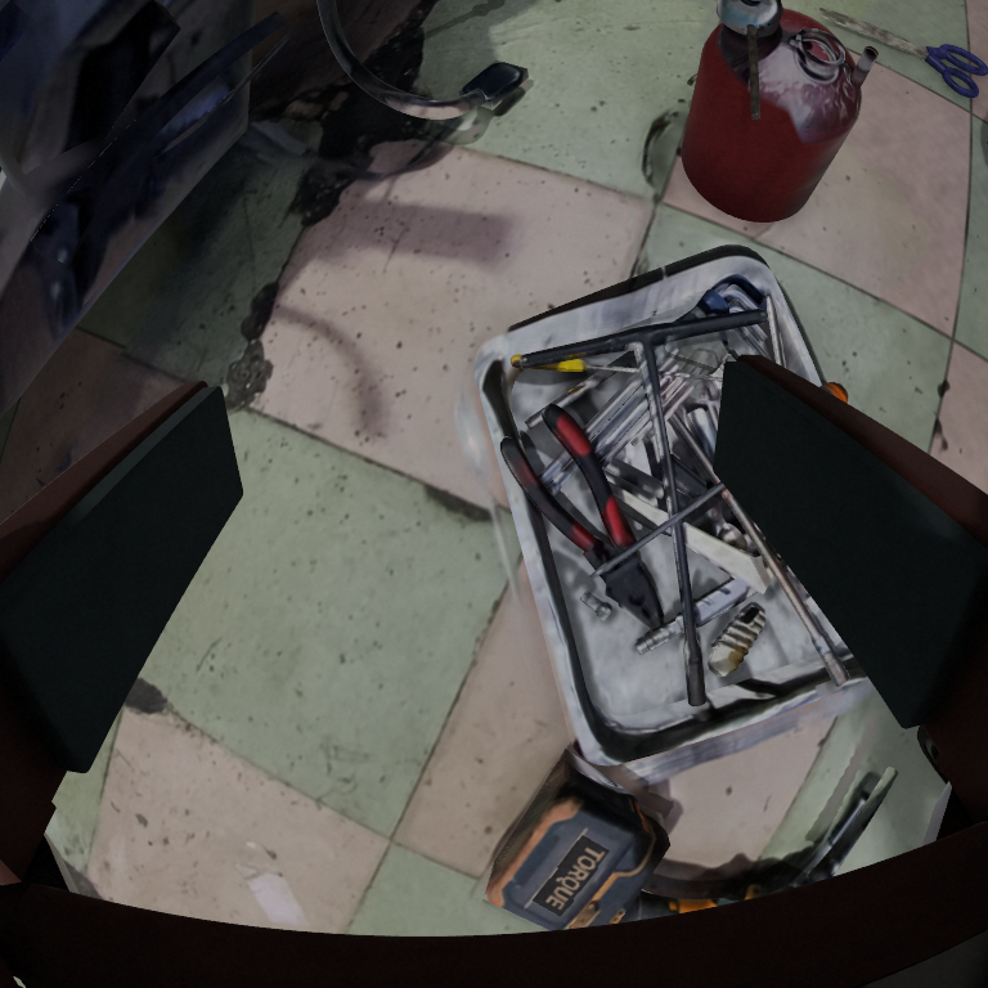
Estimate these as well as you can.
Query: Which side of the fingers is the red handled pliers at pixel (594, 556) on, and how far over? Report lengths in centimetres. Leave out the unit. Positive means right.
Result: +9.9
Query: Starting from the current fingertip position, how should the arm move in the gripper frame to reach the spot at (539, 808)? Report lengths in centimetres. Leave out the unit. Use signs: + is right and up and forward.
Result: +5.9, -35.9, +15.8
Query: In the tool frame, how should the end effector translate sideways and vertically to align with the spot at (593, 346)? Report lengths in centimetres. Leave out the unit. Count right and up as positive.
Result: +9.7, -6.8
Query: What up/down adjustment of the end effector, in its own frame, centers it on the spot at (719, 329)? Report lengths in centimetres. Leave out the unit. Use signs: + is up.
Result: -4.7
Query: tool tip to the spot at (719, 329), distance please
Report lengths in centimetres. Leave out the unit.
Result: 36.4
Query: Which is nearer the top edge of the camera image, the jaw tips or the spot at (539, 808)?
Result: the jaw tips
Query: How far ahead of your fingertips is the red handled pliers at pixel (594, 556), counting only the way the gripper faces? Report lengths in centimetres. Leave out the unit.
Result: 27.0
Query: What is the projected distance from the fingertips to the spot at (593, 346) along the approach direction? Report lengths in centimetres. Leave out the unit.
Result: 32.7
